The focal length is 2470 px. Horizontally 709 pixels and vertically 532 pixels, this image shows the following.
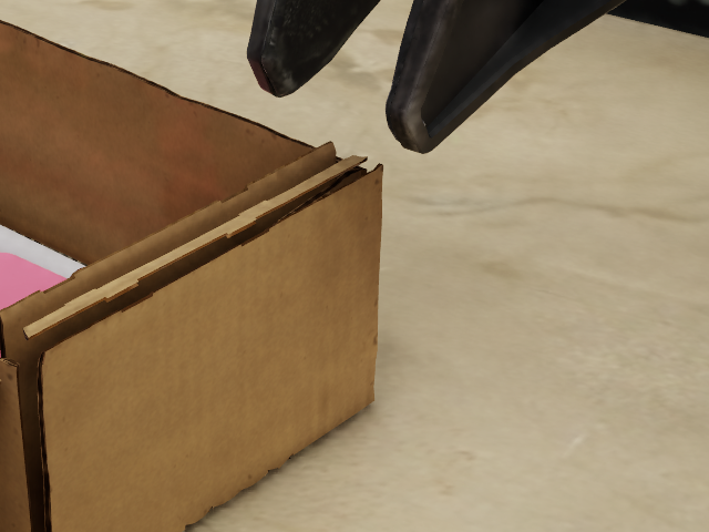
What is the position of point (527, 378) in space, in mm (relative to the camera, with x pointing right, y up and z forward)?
(35, -23, 497)

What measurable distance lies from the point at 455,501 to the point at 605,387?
5.2 cm

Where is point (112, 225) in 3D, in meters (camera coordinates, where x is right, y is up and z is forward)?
(-0.051, 0.008, 0.515)

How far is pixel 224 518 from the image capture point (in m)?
0.450

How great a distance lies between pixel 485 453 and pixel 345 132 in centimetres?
14.0

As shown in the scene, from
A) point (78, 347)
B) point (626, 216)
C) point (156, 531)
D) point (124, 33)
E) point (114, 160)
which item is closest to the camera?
point (78, 347)

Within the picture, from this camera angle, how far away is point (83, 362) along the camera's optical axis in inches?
15.98

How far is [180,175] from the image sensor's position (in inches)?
19.53

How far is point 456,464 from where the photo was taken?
468 mm

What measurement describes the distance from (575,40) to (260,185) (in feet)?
0.704

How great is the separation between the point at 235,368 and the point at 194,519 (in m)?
0.029

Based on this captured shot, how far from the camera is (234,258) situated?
0.431 meters

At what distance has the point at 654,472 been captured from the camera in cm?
46.9

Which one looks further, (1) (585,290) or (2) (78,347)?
(1) (585,290)

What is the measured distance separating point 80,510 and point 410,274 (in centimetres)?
13.5

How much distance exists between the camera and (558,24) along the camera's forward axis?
0.444 metres

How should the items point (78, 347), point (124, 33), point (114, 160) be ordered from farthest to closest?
point (124, 33)
point (114, 160)
point (78, 347)

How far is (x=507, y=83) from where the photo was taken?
2.033 feet

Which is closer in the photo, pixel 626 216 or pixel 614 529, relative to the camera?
pixel 614 529

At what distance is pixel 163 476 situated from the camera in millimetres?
434

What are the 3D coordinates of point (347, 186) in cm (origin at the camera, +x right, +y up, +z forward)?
(-0.1, 1.5, 45.2)

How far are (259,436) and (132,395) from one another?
42mm

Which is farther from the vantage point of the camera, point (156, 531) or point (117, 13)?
point (117, 13)
